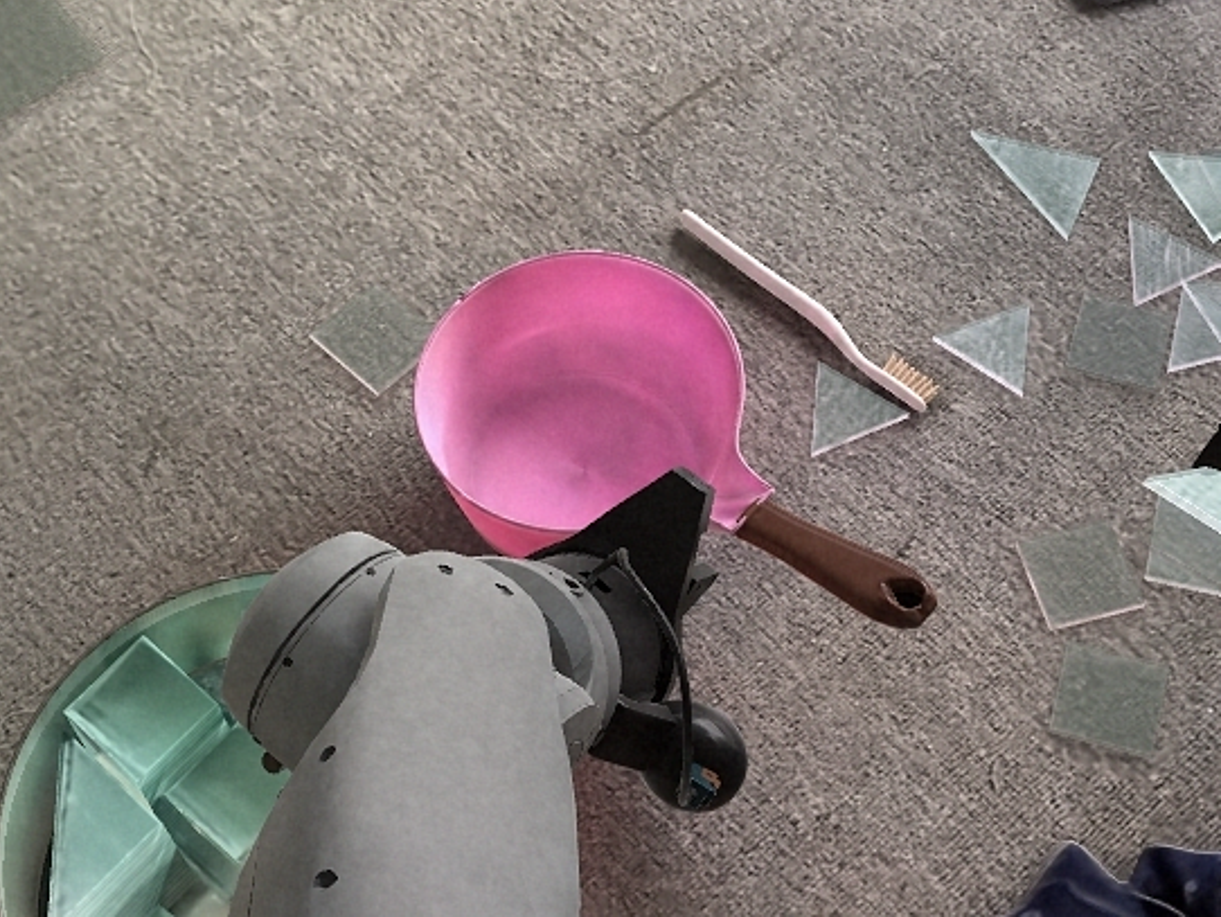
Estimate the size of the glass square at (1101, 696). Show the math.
True size: about 5.0 cm
Opposite edges: (1059, 686), (1159, 712)
Size in the image = sqrt((1159 - 1059)^2 + (712 - 686)^2) = 103 px
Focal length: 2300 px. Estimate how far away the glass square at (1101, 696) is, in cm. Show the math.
Distance = focal length * true size / size in the image = 2300 * 5.0 / 103 = 111.7 cm
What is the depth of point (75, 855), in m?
1.057
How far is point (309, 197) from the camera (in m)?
1.328
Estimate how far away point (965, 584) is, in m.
1.178
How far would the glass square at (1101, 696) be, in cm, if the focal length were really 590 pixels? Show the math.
Distance = focal length * true size / size in the image = 590 * 5.0 / 103 = 28.6 cm
